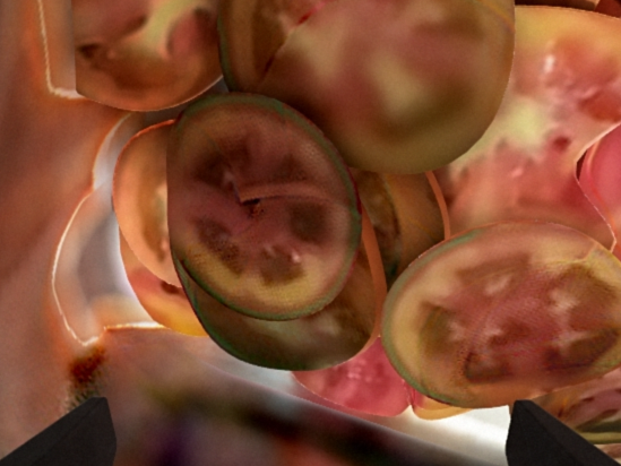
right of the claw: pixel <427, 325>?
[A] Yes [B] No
[A]
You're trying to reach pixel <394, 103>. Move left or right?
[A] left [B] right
[B]
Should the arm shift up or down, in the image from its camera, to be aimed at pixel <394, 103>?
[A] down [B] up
[B]
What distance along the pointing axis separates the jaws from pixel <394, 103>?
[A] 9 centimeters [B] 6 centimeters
[B]
